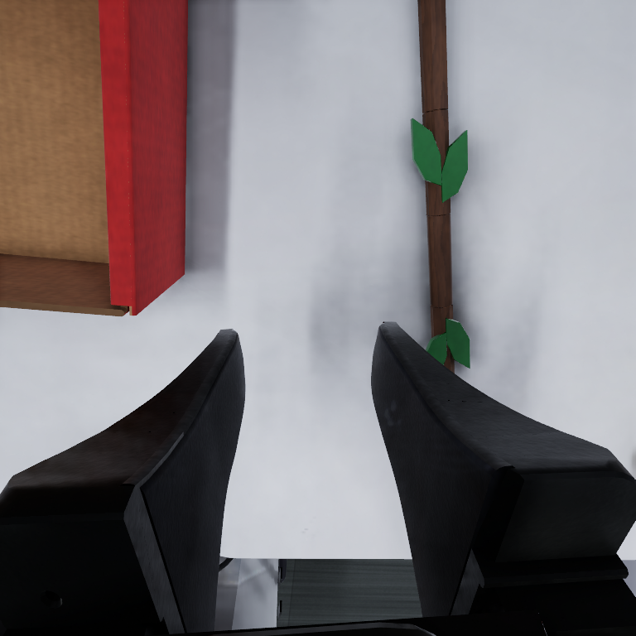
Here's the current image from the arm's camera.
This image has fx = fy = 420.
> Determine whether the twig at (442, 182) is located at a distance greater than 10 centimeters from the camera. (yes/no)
Yes.
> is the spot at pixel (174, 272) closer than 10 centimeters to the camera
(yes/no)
No.
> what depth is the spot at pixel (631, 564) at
~42.5 centimeters.
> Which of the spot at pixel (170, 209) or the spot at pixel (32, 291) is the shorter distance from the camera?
The spot at pixel (32, 291).
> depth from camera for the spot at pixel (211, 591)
~8.0 centimeters.
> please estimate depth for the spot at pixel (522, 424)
~6.8 centimeters.
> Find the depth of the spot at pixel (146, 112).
~14.1 centimeters.
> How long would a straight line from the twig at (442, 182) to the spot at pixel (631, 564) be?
~46.7 centimeters.
